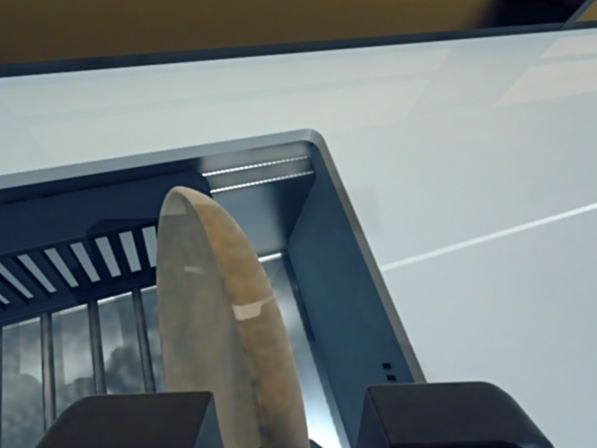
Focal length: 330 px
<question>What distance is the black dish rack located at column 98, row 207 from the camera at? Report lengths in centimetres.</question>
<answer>The black dish rack located at column 98, row 207 sits about 23.4 cm away.</answer>
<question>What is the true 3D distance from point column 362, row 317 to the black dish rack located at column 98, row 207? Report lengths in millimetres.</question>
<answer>212 mm</answer>
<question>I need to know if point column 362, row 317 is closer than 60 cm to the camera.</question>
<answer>Yes</answer>
